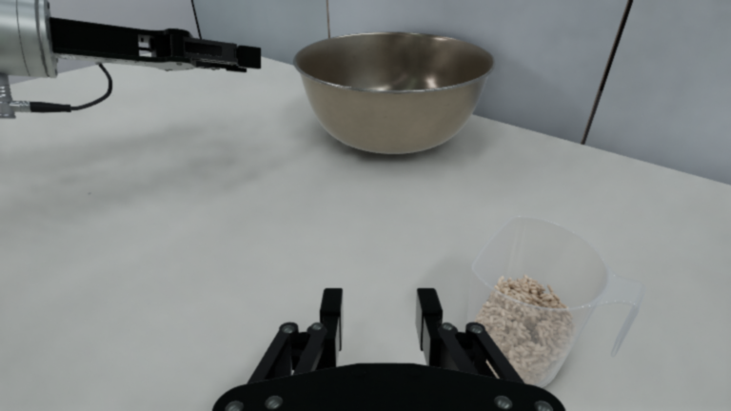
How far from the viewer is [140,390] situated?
0.23 meters

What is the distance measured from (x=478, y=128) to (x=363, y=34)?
0.633 feet

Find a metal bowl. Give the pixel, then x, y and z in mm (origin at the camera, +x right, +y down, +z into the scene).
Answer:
[420, 76], at (73, -173, 544)

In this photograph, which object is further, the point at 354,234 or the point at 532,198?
the point at 532,198

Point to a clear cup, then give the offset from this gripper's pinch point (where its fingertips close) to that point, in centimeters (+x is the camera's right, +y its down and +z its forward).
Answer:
(562, 259), offset (10.8, -1.3, 6.4)

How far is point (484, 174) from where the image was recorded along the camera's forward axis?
41.8 cm

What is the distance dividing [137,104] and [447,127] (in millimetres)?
447

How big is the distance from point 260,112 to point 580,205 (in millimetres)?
404

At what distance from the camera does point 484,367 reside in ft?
0.45

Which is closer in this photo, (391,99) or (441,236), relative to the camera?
(441,236)

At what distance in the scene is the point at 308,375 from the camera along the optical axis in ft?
0.38

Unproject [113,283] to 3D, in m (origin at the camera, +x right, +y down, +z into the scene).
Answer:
(-0.185, 0.057, 0.298)

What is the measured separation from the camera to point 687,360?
244 mm

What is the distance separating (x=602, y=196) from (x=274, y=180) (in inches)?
12.52

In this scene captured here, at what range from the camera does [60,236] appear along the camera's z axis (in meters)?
0.34

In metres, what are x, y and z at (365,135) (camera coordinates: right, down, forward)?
(0.000, -0.070, 0.405)

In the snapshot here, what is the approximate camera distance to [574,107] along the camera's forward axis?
1.517 feet

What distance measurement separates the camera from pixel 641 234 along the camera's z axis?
1.114ft

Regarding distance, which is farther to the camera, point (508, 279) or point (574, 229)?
point (574, 229)
